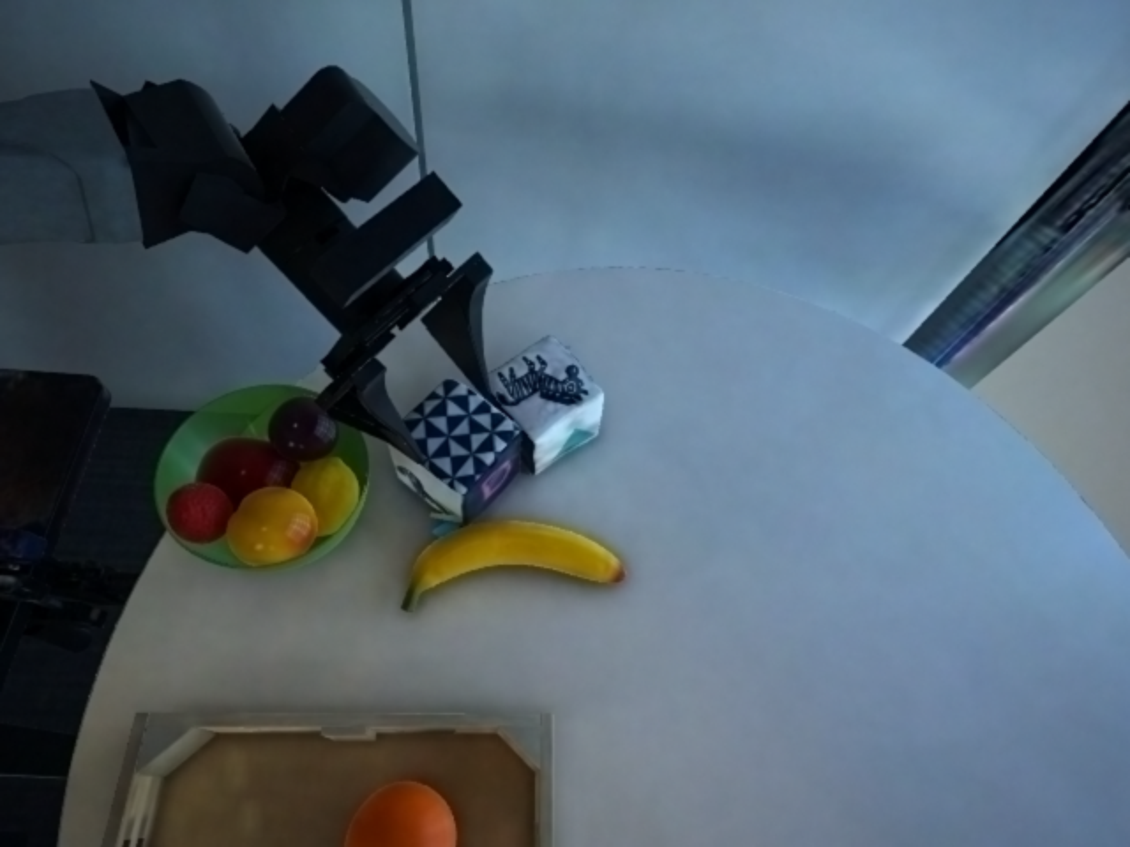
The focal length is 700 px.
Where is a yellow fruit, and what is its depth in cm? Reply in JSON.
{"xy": [285, 523], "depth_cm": 49.3}
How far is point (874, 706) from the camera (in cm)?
57.7
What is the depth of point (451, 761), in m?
0.521
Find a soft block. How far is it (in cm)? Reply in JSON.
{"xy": [544, 401], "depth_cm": 58.4}
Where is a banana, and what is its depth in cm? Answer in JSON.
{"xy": [495, 542], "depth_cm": 56.8}
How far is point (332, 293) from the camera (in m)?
0.385
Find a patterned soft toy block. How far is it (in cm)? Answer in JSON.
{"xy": [482, 463], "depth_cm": 55.0}
